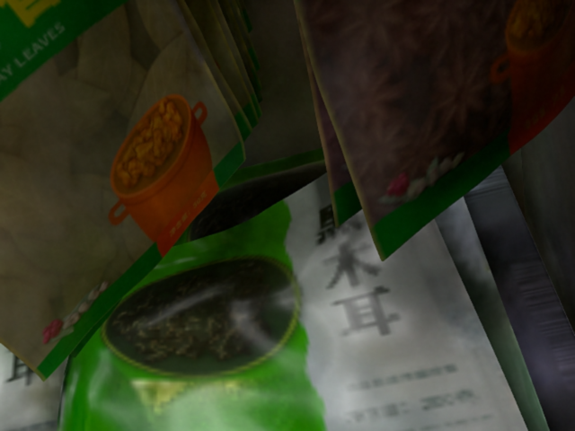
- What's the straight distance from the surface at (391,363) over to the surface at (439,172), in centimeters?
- 13.5 cm.
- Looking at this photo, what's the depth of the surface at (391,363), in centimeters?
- 30.7 cm.
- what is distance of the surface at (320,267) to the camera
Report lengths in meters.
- 0.331 m.
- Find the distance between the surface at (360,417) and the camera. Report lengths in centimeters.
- 30.3 cm.
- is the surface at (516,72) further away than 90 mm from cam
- Yes.
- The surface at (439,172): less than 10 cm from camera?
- No.
